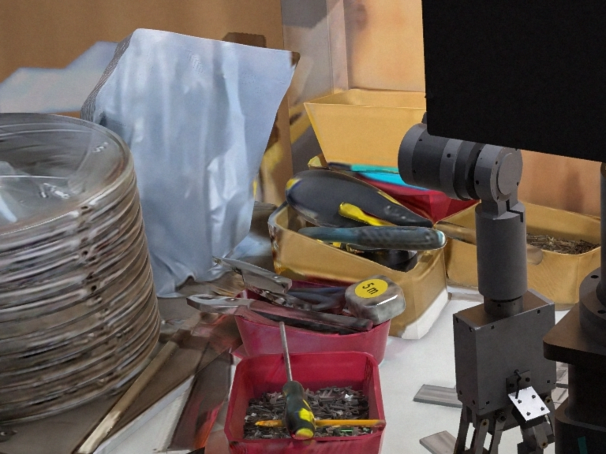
Is pixel <394, 182> less than 10 feet from the camera? (yes/no)
Yes.

What is the distance between the loose grey bar at <436, 392> and the wooden stick at <85, 448>, measured point to point (feet)? Just the number.
1.3

I need the actual distance from the metal pliers at <282, 310> to pixel <394, 182>, not the on-screen one. Give it in feet. Just the number.
0.9

How much distance separates the camera from the metal pliers at <282, 310> (feet)? Just the number.
7.9

Is pixel <161, 161> less than 4 feet from the camera? (yes/no)
No.

Say the depth of the wooden stick at <85, 448>. Give it in feet. Just the number.
7.4

